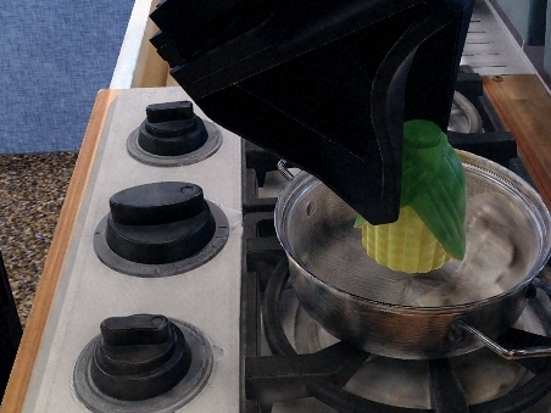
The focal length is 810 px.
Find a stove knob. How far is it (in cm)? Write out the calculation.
Position in the image: (176, 206)
Opposite edges: (107, 222), (215, 222)
Apparent size = 215 - 107 = 108 px
True size: about 4.6 cm
Distance = focal length * true size / apparent size = 810 * 4.6 / 108 = 34.5 cm
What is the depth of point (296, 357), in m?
0.27
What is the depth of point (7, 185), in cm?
134.8
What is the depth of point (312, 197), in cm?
31.3
